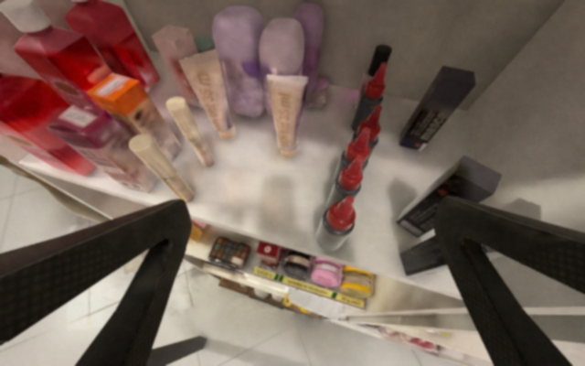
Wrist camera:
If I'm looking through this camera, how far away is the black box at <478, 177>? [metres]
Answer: 0.163 metres.
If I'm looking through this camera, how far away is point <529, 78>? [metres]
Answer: 0.254 metres.
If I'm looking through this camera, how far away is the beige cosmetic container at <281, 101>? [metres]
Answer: 0.226 metres.
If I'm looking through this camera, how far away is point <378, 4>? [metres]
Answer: 0.280 metres.
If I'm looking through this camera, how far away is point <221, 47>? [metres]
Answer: 0.255 metres.
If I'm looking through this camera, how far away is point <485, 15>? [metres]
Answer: 0.261 metres.
